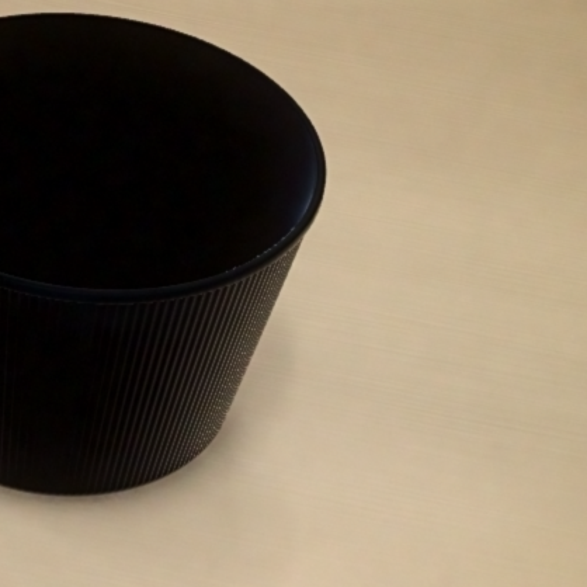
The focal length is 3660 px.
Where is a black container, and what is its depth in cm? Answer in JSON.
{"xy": [27, 347], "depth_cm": 93.1}
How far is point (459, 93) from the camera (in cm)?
115.2
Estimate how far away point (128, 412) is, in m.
0.952
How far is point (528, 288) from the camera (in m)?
1.075
